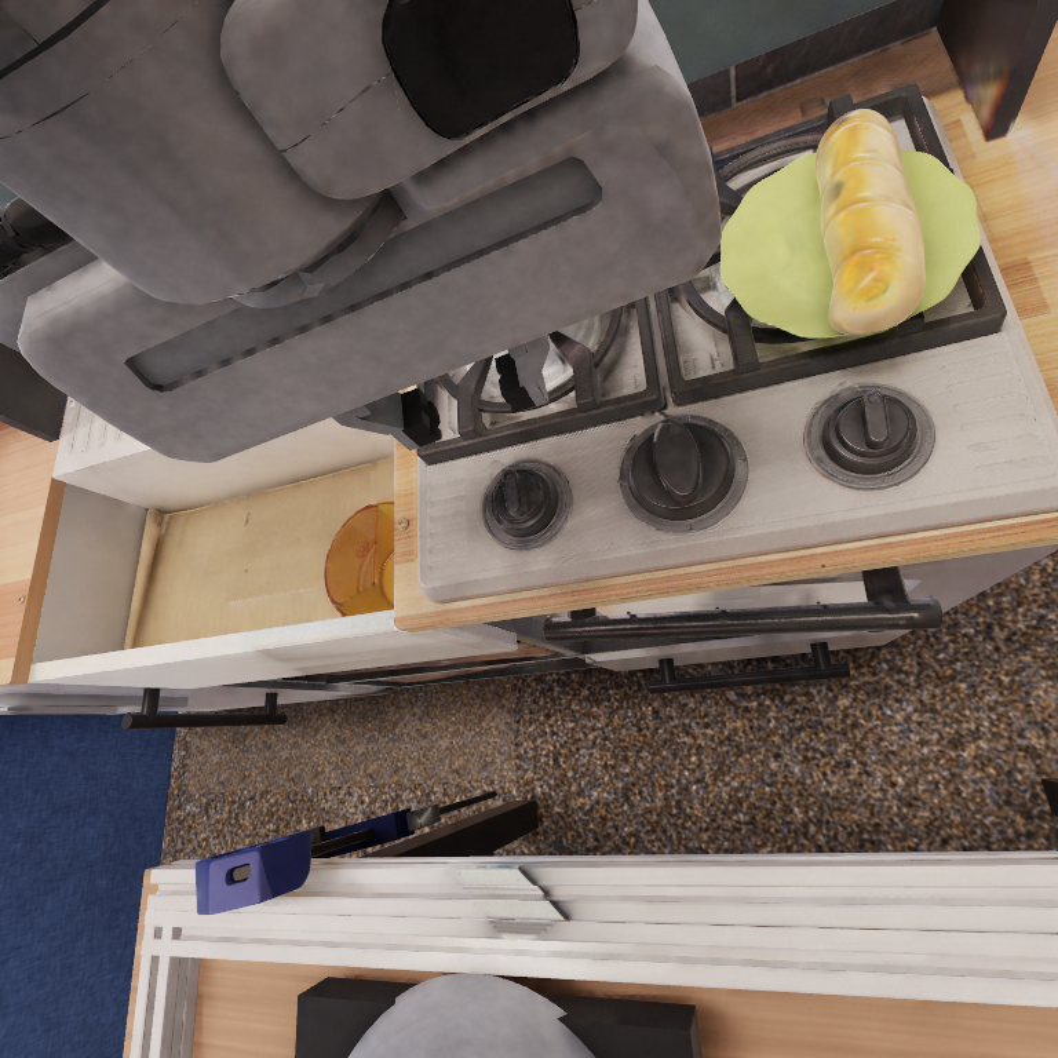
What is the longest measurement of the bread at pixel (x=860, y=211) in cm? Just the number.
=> 9.0
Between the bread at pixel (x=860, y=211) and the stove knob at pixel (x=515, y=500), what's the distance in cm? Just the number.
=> 18.0
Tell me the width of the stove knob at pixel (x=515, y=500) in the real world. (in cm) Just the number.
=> 3.4
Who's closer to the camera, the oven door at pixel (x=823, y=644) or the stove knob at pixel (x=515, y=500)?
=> stove knob
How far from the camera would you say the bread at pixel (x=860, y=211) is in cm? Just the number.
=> 22.6
